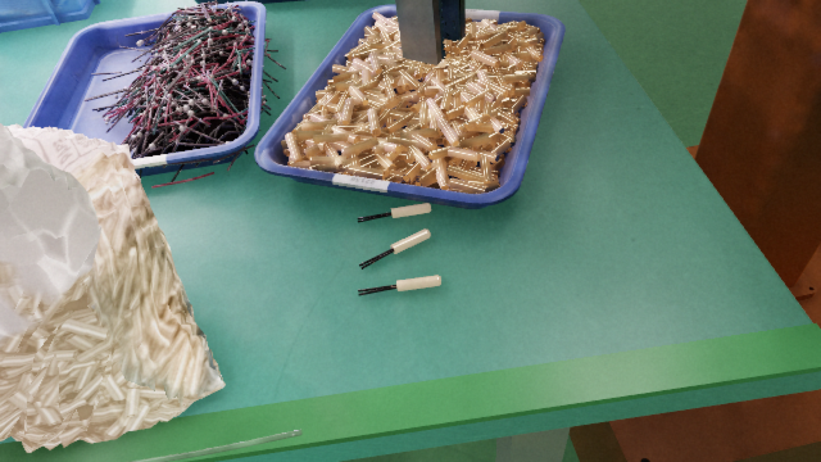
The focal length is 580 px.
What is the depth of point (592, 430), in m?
0.827
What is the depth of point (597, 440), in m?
0.814
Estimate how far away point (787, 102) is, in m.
0.624
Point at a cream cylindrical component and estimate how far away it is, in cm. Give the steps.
Location: (426, 280)
Endpoints: (358, 291), (441, 280)
Size in the image = sqrt((441 - 358)**2 + (291 - 280)**2) = 84 px
True size ~ 4.4 cm
Depth = focal length * true size / size in the image = 580 * 4.4 / 84 = 30.4 cm
